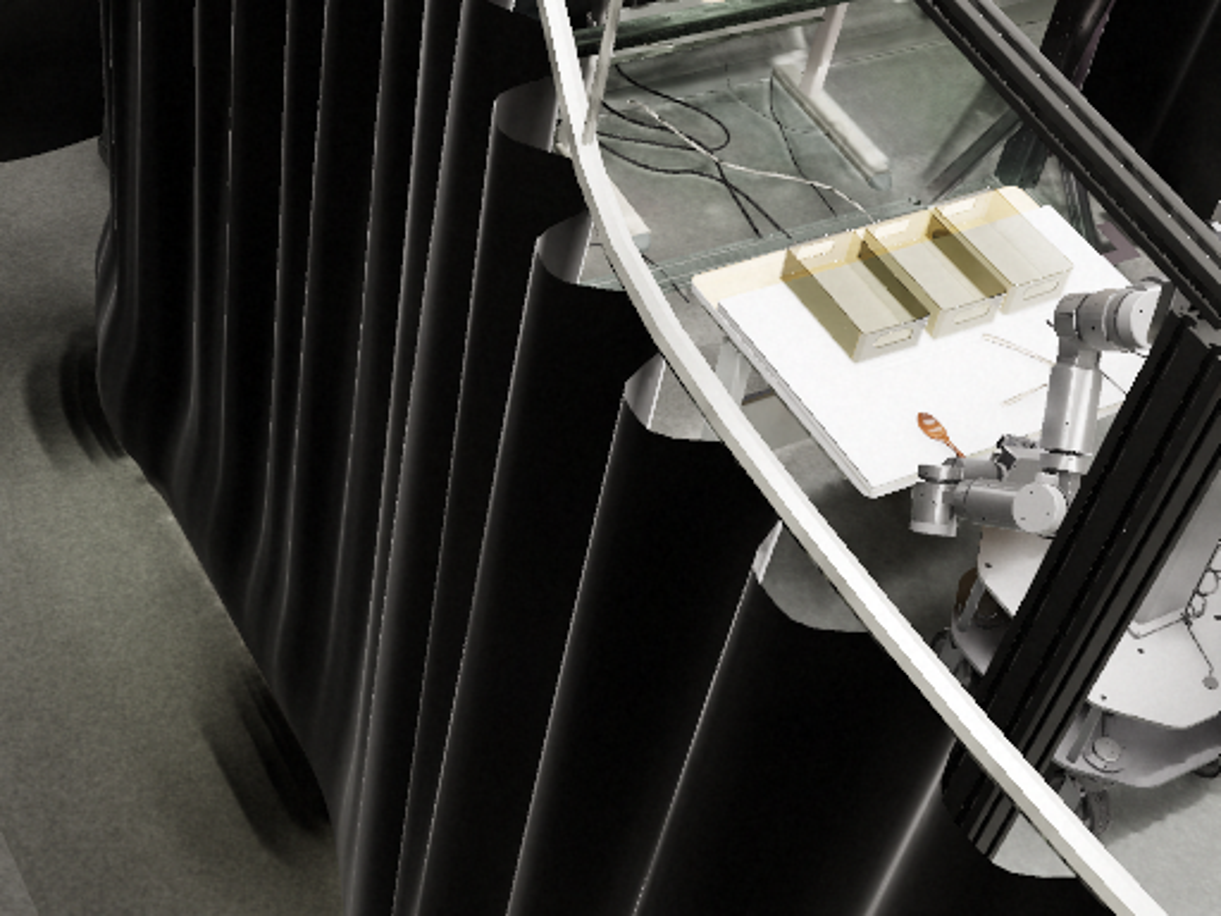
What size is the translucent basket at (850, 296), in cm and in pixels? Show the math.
Real size ≈ 28.2 cm
Edges: (802, 241), (903, 350)
Apparent size = √((903 − 802)² + (350 − 241)²) = 149 px
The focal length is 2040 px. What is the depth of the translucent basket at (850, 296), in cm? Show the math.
Distance from the camera = focal length × real size ÷ apparent size = 2040 × 28.2 ÷ 149 = 386.1 cm
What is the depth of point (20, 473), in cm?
407.3
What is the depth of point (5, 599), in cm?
385.5
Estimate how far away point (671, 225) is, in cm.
485.6
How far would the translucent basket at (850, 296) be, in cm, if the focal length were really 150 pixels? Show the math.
Distance from the camera = focal length × real size ÷ apparent size = 150 × 28.2 ÷ 149 = 28.4 cm
